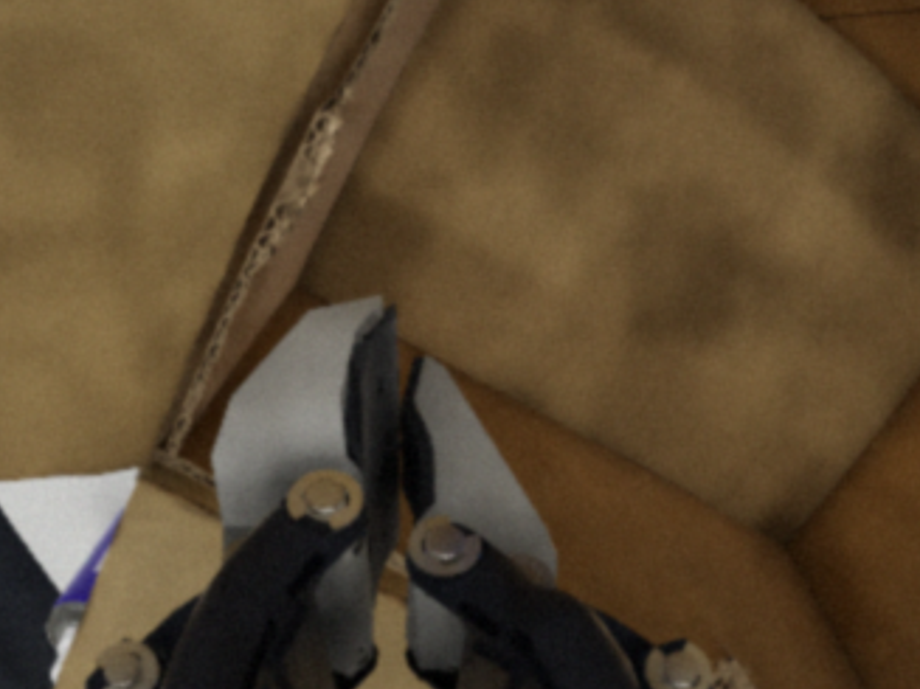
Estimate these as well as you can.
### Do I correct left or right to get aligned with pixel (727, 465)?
Right.

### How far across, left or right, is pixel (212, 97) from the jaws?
Left by 3 centimetres.

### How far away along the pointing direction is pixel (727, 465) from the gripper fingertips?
Approximately 11 centimetres.

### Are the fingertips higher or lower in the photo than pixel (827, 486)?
Higher.

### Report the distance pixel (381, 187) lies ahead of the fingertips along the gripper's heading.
Approximately 16 centimetres.

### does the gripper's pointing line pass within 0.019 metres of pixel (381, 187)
No.

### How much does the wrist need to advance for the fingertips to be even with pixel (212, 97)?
Approximately 2 centimetres.

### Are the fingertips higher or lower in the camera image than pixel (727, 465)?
Higher.

